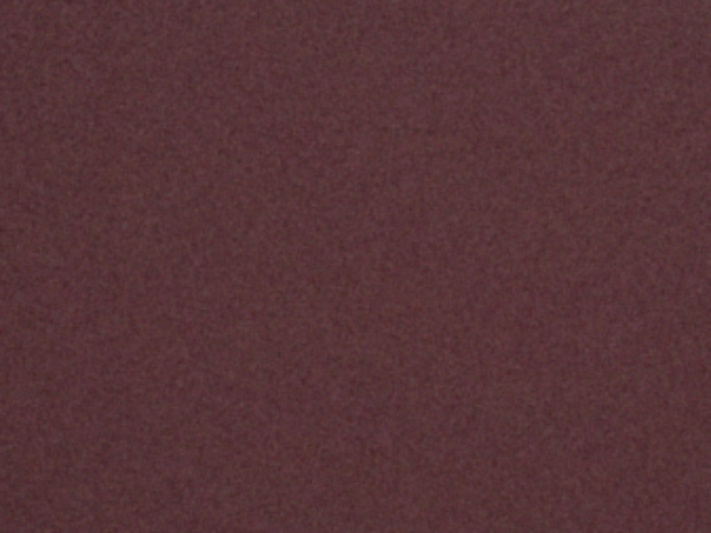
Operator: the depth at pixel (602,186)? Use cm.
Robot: 2.1 cm
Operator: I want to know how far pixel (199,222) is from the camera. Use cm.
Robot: 2.0 cm
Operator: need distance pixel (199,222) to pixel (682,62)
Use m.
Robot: 0.011 m
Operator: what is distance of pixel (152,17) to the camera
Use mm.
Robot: 21 mm
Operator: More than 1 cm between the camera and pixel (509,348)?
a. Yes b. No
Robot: a.
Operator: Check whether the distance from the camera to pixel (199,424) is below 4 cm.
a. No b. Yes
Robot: b.
